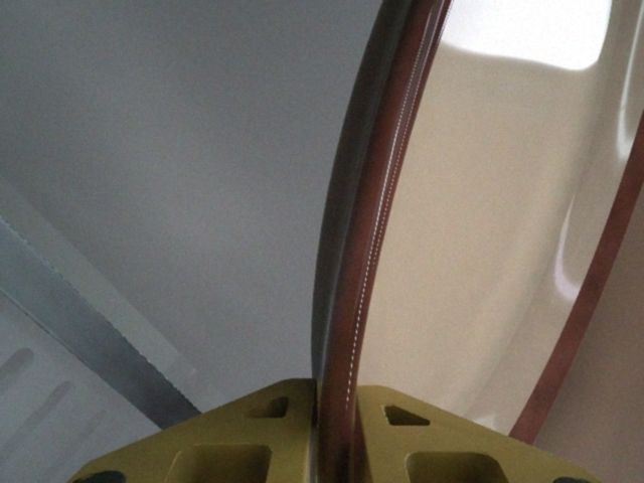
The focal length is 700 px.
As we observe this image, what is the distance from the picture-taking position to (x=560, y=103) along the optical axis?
0.19m

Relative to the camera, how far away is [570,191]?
0.23m

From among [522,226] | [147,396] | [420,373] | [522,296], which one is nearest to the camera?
[147,396]

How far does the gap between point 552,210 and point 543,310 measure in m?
0.03

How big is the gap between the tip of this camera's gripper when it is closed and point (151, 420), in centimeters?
3.8

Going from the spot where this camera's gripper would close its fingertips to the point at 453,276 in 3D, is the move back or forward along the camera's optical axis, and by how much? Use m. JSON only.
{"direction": "forward", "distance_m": 0.054}

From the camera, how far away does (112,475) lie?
7.5 cm

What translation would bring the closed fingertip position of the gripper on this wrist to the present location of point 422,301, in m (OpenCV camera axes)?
(0.020, -0.012, 0.042)

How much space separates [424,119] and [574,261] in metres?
0.14

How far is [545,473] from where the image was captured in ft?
0.25

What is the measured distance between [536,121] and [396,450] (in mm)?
120

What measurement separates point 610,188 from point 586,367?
0.229 feet

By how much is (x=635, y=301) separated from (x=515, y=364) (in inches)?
3.11

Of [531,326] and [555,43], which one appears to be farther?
[531,326]

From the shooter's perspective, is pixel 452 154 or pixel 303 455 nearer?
pixel 303 455

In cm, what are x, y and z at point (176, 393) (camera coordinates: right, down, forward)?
(-2.7, 2.8, 12.8)

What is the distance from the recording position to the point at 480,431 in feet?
0.28

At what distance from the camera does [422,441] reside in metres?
0.08

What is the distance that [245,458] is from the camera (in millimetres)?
84

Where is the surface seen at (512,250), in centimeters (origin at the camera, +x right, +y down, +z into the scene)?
(5.4, 0.2, 19.8)

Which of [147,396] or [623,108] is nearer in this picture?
[147,396]

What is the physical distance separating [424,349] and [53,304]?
0.09 meters

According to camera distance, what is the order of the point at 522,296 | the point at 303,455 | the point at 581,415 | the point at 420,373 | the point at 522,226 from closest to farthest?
the point at 303,455, the point at 420,373, the point at 522,226, the point at 522,296, the point at 581,415

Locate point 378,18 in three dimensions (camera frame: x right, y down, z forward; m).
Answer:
(0.008, -0.030, 0.093)

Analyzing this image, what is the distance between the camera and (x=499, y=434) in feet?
0.28

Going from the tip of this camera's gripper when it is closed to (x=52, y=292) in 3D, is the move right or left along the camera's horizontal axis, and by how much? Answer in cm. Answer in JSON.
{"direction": "left", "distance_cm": 4.1}

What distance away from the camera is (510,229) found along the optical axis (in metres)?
0.19
